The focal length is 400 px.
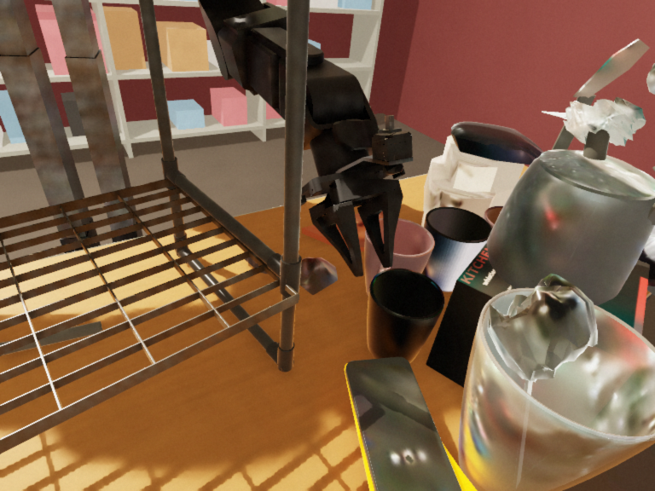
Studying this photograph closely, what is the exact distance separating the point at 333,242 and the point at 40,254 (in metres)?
0.280

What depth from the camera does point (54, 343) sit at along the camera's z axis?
1.448 feet

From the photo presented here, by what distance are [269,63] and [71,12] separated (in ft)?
1.297

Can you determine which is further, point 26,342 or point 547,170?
point 547,170

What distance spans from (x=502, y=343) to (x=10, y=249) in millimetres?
442

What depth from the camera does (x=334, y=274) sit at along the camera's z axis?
58.5 centimetres

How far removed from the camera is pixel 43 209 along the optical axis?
427 mm

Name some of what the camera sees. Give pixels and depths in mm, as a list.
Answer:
- small black cup (411, 319): 398 mm
- kettle lid (598, 173): 331 mm
- black phone (416, 444): 351 mm

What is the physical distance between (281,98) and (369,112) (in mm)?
111

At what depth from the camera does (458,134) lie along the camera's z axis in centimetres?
59.6

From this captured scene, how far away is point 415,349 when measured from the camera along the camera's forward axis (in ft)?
1.442

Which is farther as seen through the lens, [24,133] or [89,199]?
[24,133]

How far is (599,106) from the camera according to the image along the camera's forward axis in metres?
0.328

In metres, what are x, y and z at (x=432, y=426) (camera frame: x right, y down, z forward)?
(0.098, 0.168, 0.366)

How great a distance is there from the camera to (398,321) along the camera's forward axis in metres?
0.404

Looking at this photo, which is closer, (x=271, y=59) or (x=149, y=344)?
(x=149, y=344)

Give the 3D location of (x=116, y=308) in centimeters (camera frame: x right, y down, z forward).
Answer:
(-17.6, 5.2, 32.9)

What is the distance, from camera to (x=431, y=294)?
0.452m
